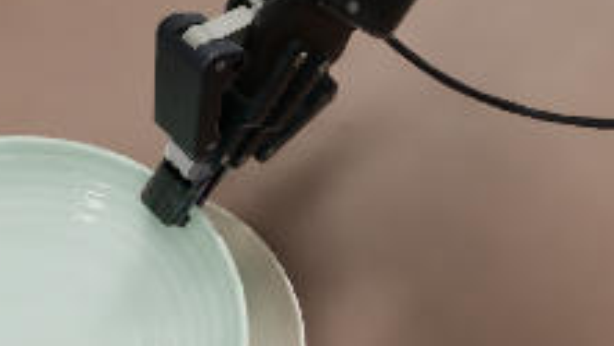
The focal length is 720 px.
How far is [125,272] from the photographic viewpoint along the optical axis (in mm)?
347

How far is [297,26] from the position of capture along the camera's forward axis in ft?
0.97

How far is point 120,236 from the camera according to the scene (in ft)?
1.16

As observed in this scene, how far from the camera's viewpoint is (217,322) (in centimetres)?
32.7

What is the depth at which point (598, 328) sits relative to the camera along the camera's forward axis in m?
0.44

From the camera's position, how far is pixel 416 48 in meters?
0.56

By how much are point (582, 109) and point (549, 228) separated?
0.12 meters

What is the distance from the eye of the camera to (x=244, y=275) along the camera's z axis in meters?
0.41

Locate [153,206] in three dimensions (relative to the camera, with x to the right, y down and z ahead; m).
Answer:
(-0.070, 0.016, 0.340)

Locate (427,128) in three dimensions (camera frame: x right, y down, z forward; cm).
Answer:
(8.8, -3.2, 51.2)

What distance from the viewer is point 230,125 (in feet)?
1.03

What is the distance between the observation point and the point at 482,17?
1.940 feet

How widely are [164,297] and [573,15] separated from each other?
1.481 ft

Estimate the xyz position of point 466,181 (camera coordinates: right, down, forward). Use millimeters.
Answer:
(111, 6, 490)
